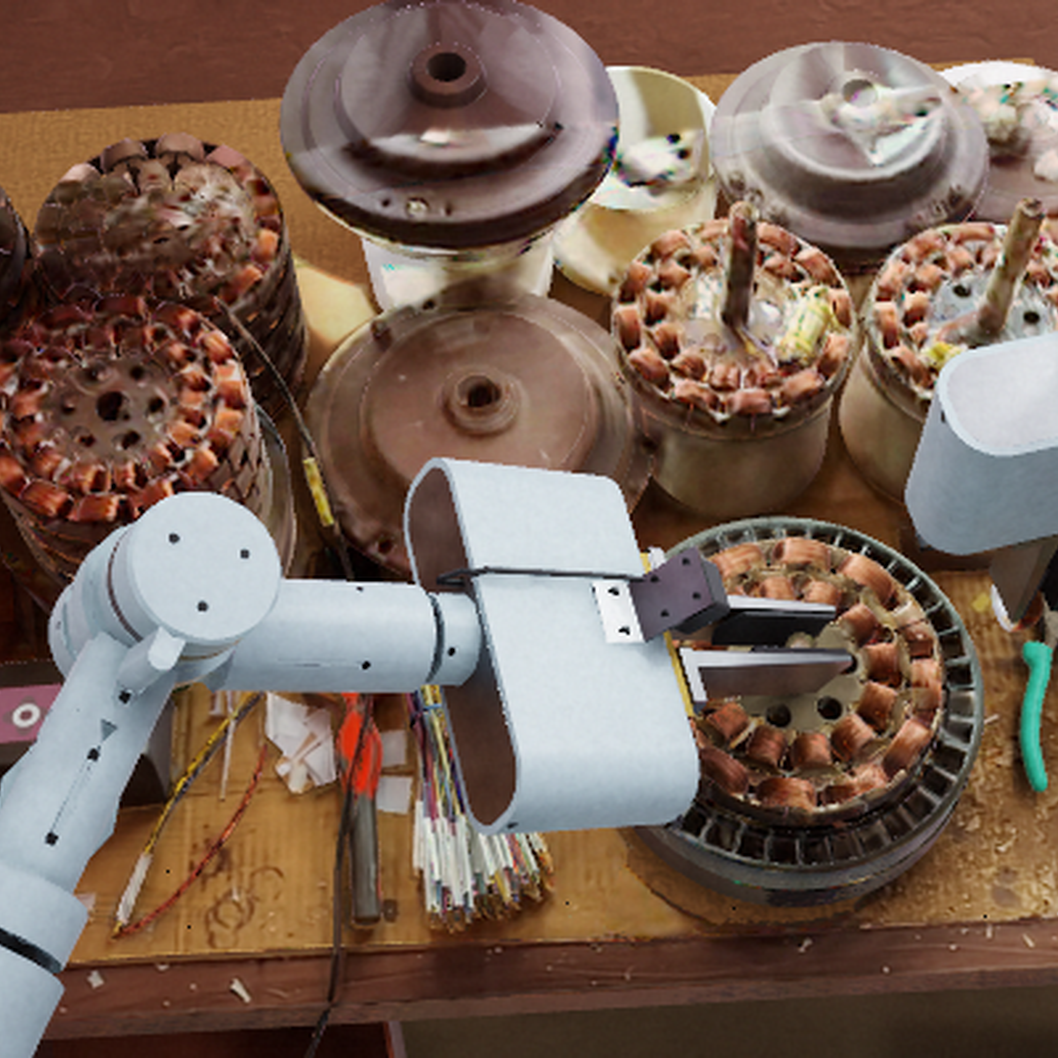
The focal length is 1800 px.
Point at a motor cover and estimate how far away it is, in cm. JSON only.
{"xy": [514, 133], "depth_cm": 86.2}
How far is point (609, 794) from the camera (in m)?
0.69
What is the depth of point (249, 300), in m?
0.87
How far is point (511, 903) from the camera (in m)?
0.83
